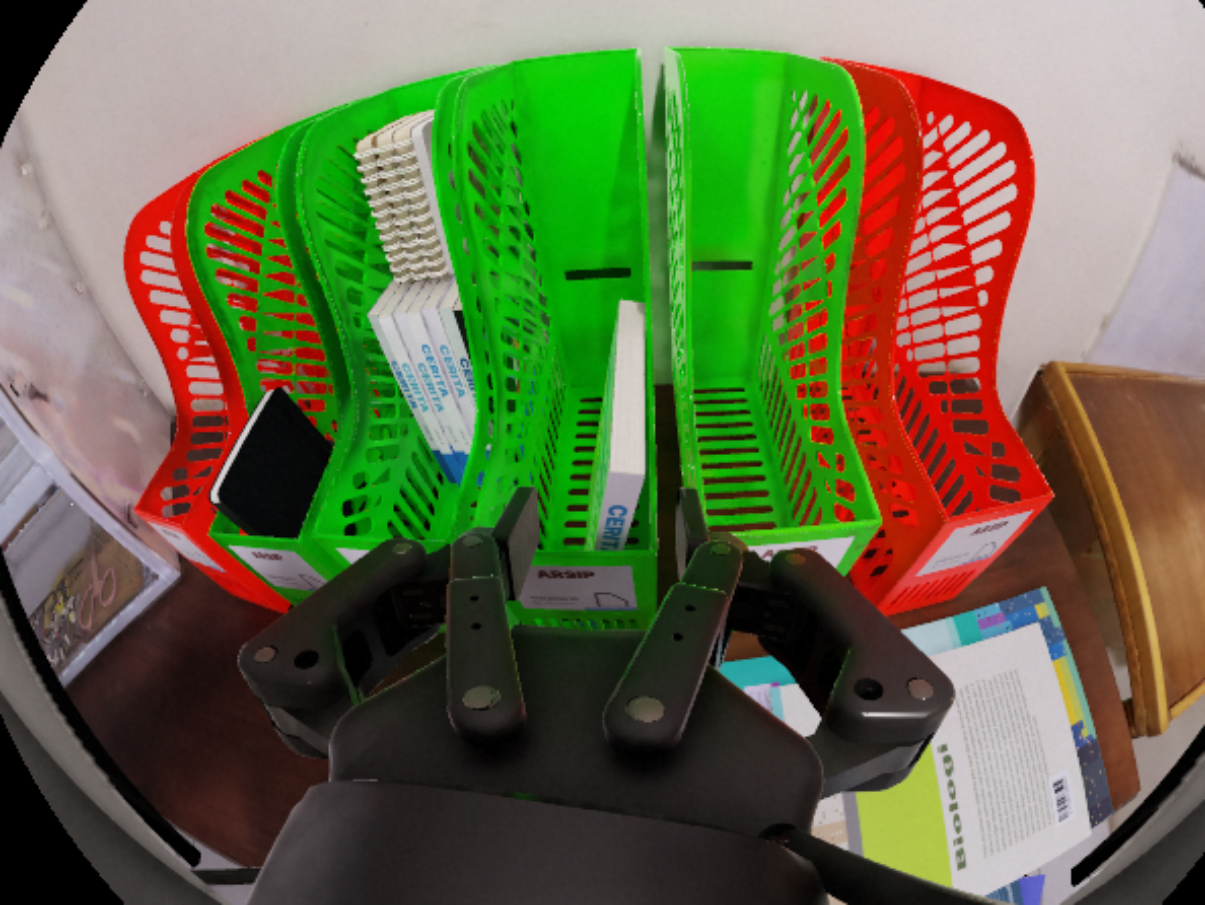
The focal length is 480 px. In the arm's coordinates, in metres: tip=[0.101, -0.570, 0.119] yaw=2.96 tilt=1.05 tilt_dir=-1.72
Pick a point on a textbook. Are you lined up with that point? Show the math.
Textbook: at (944, 634)
Where the gripper would land, going straight down: (634, 648)
Error right in the image ~ 0.210 m
Error up in the image ~ -0.013 m (as if seen from straight overhead; perspective puts the point's pixel above the landing spot)
Image right, in the arm's axes = (cos(yaw), sin(yaw)) = (cos(2.96), sin(2.96)) = (-0.984, 0.181)
Image up, in the arm's axes = (-sin(yaw), cos(yaw)) = (-0.181, -0.984)
Move = error right * image right + error up * image up = 0.210 * (-0.984, 0.181) + (-0.013) * (-0.181, -0.984) = (-0.204, 0.051) m
Goal = tip + move = (0.101, -0.570) + (-0.204, 0.051) = (-0.103, -0.519) m
Length of the move = sqrt((-0.204)**2 + 0.051**2) = 0.210 m
Lined up (within 0.02 m)? 0.210 >= 0.02, so no
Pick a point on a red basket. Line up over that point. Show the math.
Red basket: at (958, 546)
Where the gripper would land, going straight down: (634, 648)
Error right in the image ~ 0.179 m
Error up in the image ~ 0.011 m
Image right, in the arm's axes = (cos(yaw), sin(yaw)) = (cos(2.96), sin(2.96)) = (-0.984, 0.181)
Image up, in the arm's axes = (-sin(yaw), cos(yaw)) = (-0.181, -0.984)
Move = error right * image right + error up * image up = 0.179 * (-0.984, 0.181) + 0.011 * (-0.181, -0.984) = (-0.178, 0.022) m
Goal = tip + move = (0.101, -0.570) + (-0.178, 0.022) = (-0.077, -0.548) m
Length of the move = sqrt((-0.178)**2 + 0.022**2) = 0.179 m
Lined up before the move (within 0.02 m)? 0.179 >= 0.02, so no
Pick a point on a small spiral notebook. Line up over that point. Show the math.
Small spiral notebook: at (372, 173)
Where the gripper would land, going straight down: (634, 648)
Error right in the image ~ -0.137 m
Error up in the image ~ 0.158 m
Image right, in the arm's axes = (cos(yaw), sin(yaw)) = (cos(2.96), sin(2.96)) = (-0.984, 0.181)
Image up, in the arm's axes = (-sin(yaw), cos(yaw)) = (-0.181, -0.984)
Move = error right * image right + error up * image up = -0.137 * (-0.984, 0.181) + 0.158 * (-0.181, -0.984) = (0.106, -0.180) m
Goal = tip + move = (0.101, -0.570) + (0.106, -0.180) = (0.207, -0.750) m
Length of the move = sqrt(0.106**2 + (-0.180)**2) = 0.209 m
Lined up before the move (within 0.02 m)? 0.209 >= 0.02, so no
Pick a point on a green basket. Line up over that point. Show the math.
Green basket: at (587, 212)
Where the gripper would land, going straight down: (634, 648)
Error right in the image ~ -0.029 m
Error up in the image ~ 0.242 m
Image right, in the arm's axes = (cos(yaw), sin(yaw)) = (cos(2.96), sin(2.96)) = (-0.984, 0.181)
Image up, in the arm's axes = (-sin(yaw), cos(yaw)) = (-0.181, -0.984)
Move = error right * image right + error up * image up = -0.029 * (-0.984, 0.181) + 0.242 * (-0.181, -0.984) = (-0.015, -0.243) m
Goal = tip + move = (0.101, -0.570) + (-0.015, -0.243) = (0.086, -0.813) m
Length of the move = sqrt((-0.015)**2 + (-0.243)**2) = 0.243 m
Lined up before the move (within 0.02 m)? 0.243 >= 0.02, so no
